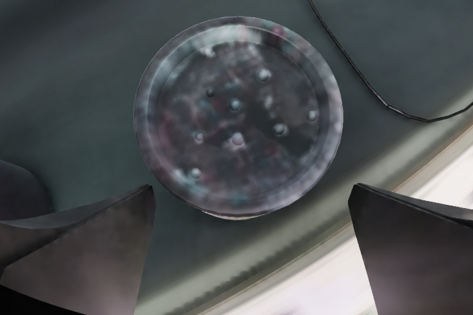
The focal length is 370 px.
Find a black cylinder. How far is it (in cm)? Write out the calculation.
Pixel: (227, 79)
Edges: (165, 44), (310, 189)
Span in the image = √((310 − 165)² + (189 − 44)²) = 205 px
Actual span ≈ 7.1 cm
Depth = focal length × actual span / span in the image = 370 × 7.1 / 205 = 12.8 cm
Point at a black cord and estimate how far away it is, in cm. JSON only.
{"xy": [420, 120], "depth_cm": 22.2}
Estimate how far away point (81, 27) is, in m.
0.245
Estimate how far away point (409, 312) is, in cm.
8.2
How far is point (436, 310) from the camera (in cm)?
6.9
